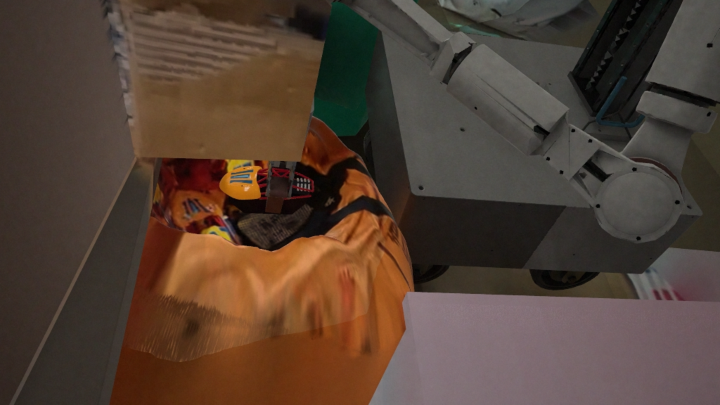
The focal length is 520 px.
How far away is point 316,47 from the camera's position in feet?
1.19

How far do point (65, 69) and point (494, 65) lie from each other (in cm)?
32.4

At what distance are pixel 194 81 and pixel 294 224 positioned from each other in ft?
1.25

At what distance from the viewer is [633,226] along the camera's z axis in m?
0.42

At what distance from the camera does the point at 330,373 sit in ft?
2.24

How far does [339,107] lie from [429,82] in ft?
1.28

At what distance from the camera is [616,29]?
102.6cm

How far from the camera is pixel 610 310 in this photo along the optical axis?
262 mm

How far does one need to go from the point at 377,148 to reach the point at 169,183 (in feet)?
1.77

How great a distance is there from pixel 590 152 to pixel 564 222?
550 millimetres

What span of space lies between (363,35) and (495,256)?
0.63 metres

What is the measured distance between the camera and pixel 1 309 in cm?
28.3

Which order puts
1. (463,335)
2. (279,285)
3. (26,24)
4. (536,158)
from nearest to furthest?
(463,335) < (26,24) < (279,285) < (536,158)

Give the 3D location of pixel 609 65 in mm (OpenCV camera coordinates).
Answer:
(505, -278, 1047)

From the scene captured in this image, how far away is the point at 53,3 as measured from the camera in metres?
0.29

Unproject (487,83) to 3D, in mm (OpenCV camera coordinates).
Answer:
(109, -102, 442)

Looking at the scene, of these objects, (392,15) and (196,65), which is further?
(392,15)

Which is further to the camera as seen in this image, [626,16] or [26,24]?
[626,16]

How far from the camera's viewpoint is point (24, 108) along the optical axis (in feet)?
0.90

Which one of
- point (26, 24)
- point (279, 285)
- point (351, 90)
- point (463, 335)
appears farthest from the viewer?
point (351, 90)

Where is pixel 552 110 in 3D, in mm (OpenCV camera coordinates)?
(160, -76, 430)

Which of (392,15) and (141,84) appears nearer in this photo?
(141,84)

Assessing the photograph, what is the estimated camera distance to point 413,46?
49.2cm
